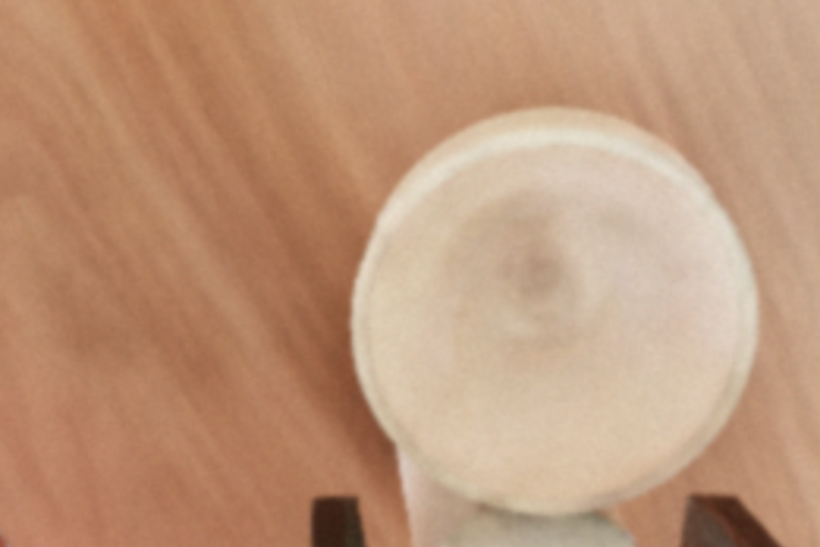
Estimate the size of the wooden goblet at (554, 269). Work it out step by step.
True size ≈ 4.8 cm
Opposite edges: (554, 107), (554, 515)
Size in pixels = 515 - 107 = 408 px
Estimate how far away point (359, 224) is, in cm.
20.2
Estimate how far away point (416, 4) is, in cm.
18.9
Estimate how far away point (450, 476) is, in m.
0.136
